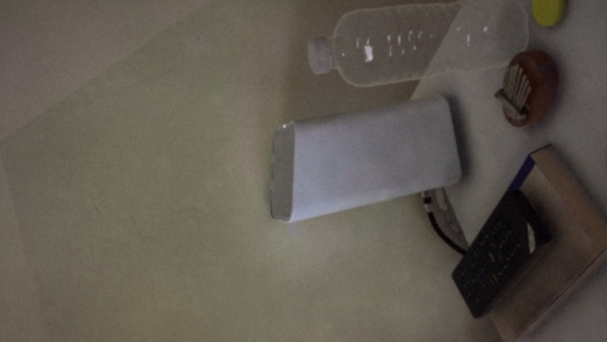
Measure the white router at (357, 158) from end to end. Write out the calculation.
True size ≈ 22.0 cm
Edges: (272, 174), (463, 139)
Size in the image = √((463 - 272)² + (174 - 139)²) = 194 px
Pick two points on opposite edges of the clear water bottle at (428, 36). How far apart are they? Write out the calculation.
True size ≈ 6.0 cm
Edges: (424, 4), (434, 75)
Size in the image = √((434 - 424)² + (75 - 4)²) = 72 px
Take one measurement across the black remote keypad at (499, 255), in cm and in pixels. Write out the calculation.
True size ≈ 5.8 cm
Edges: (476, 237), (523, 274)
Size in the image = √((523 - 476)² + (274 - 237)²) = 60 px
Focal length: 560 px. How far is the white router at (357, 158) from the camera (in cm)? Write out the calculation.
Distance = focal length · true size / size in the image = 560 · 22.0 / 194 = 63.5 cm
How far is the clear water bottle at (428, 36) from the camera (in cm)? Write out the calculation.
Distance = focal length · true size / size in the image = 560 · 6.0 / 72 = 46.7 cm
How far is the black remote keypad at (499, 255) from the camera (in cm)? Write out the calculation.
Distance = focal length · true size / size in the image = 560 · 5.8 / 60 = 54.1 cm
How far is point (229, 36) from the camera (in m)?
0.775
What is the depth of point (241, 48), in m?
0.772
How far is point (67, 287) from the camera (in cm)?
60.5
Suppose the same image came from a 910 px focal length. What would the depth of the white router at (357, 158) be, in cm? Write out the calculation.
Distance = focal length · true size / size in the image = 910 · 22.0 / 194 = 103.2 cm
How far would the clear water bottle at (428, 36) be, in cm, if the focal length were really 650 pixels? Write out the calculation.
Distance = focal length · true size / size in the image = 650 · 6.0 / 72 = 54.2 cm
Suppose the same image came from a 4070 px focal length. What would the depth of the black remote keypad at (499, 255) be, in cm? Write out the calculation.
Distance = focal length · true size / size in the image = 4070 · 5.8 / 60 = 393.4 cm
